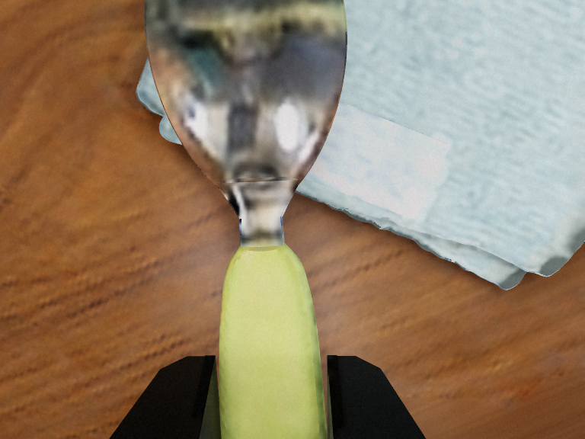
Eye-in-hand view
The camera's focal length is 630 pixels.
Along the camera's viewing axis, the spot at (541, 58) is 136 mm out.
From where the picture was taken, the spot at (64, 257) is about 170 mm away.
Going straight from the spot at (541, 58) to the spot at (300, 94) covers 63 mm.
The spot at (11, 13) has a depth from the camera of 147 mm.
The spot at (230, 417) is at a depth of 123 mm.
